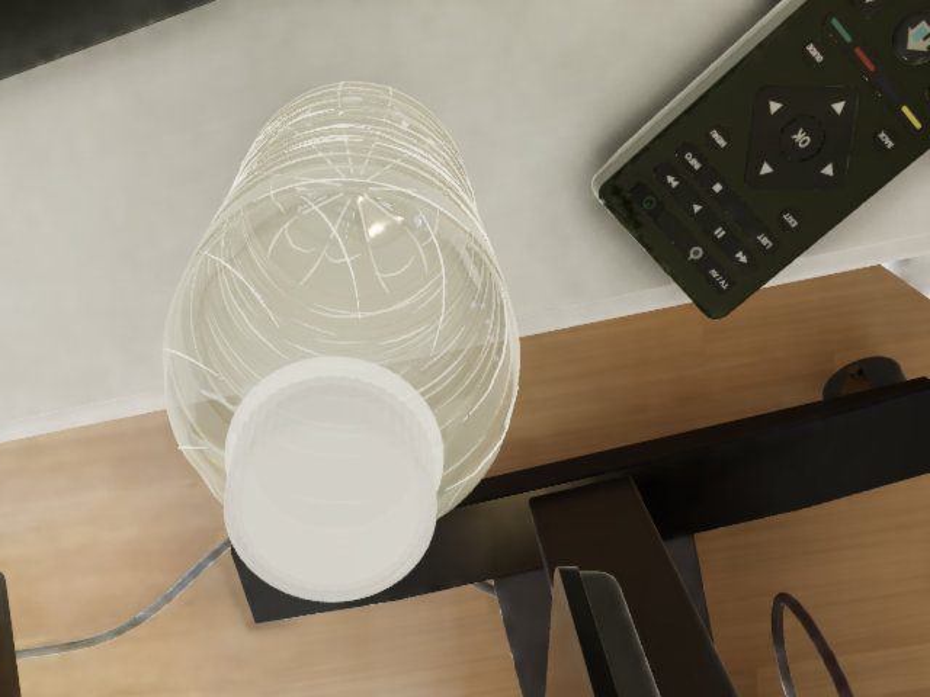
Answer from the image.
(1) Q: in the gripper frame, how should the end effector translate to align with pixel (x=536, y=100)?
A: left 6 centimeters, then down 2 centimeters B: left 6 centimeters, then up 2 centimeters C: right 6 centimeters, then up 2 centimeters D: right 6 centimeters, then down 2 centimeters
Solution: C
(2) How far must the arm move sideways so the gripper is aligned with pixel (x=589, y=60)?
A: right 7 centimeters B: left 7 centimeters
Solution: A
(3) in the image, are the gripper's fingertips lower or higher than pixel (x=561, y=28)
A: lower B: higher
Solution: A
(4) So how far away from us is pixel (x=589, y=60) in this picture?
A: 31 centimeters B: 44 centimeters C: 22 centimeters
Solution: A
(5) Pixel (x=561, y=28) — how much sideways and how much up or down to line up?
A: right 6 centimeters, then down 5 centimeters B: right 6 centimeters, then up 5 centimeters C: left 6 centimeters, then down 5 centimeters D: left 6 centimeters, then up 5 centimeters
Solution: B
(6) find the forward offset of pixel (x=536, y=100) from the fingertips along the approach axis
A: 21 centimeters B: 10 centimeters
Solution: A
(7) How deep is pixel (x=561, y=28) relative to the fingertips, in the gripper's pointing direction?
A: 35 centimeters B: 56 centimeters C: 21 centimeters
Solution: C
